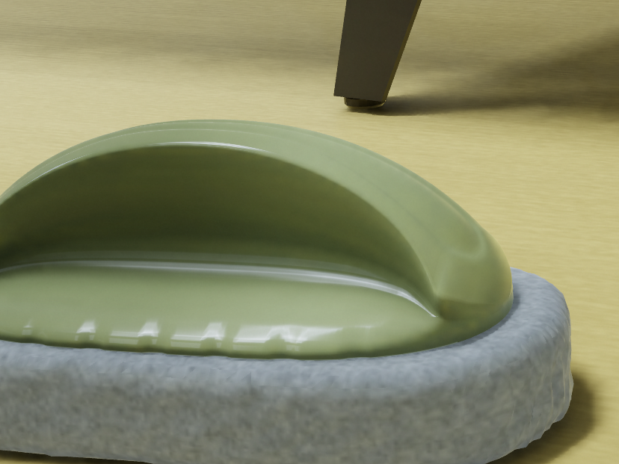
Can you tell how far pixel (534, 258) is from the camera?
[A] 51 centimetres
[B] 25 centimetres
A
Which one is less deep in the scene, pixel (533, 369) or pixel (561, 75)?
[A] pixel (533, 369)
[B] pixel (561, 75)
A
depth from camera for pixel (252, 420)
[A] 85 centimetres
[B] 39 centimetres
B
